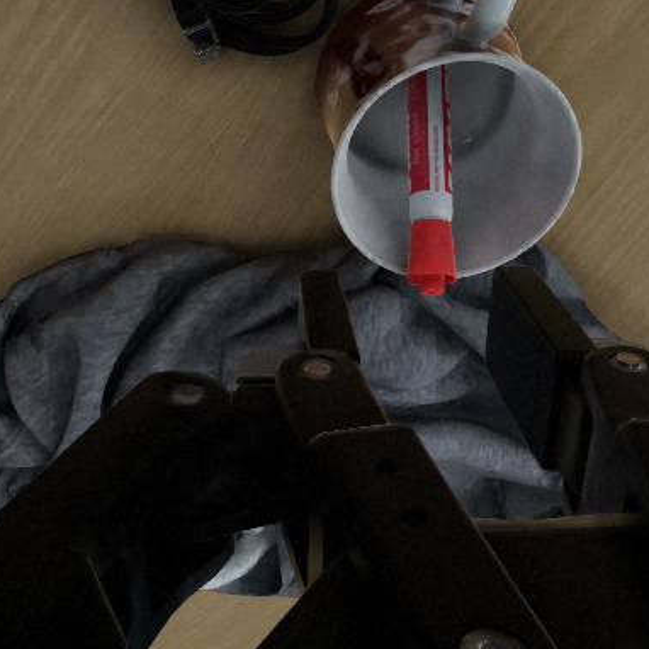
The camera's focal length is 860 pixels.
how much behind point 622,350 is point 201,272
A. 0.578 m
B. 0.409 m
C. 0.290 m
=> C
Less than 0.7 m from the camera: is that where point 112,45 is?
A. Yes
B. No
=> A
depth of point 479,286 relative to point 79,547, how much more
A. 0.456 m
B. 0.318 m
C. 0.655 m
=> B
Estimate depth: point 282,379.
A. 0.229 m
B. 0.120 m
=> B
distance from point 136,208 to point 282,379?
A. 0.206 m
B. 0.131 m
C. 0.322 m
=> C
distance camera point 136,208
A. 0.195 m
B. 0.423 m
=> B
